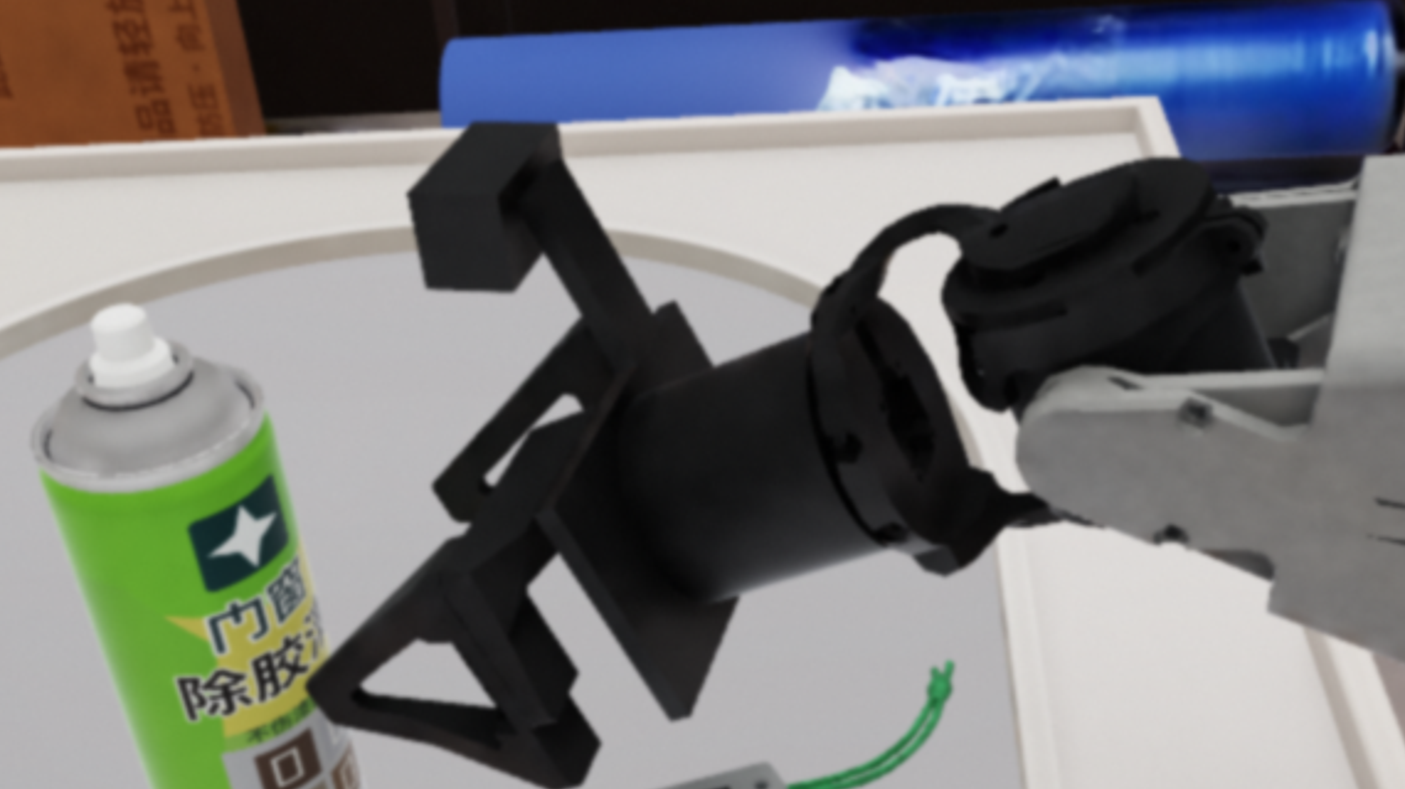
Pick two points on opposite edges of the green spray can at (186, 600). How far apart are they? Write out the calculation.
Physical size ≈ 6.3 cm
Edge pixels: (96, 633), (307, 558)
Apparent size = √((307 - 96)² + (633 - 558)²) = 224 px
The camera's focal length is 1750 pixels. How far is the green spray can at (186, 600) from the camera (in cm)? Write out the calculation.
Depth = focal length · physical size / apparent size = 1750 · 6.3 / 224 = 49.2 cm
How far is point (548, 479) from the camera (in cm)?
42.3
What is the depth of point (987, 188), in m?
0.923
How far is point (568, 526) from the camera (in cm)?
40.2
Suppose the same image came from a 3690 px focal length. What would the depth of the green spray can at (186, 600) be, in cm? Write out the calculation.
Depth = focal length · physical size / apparent size = 3690 · 6.3 / 224 = 103.8 cm
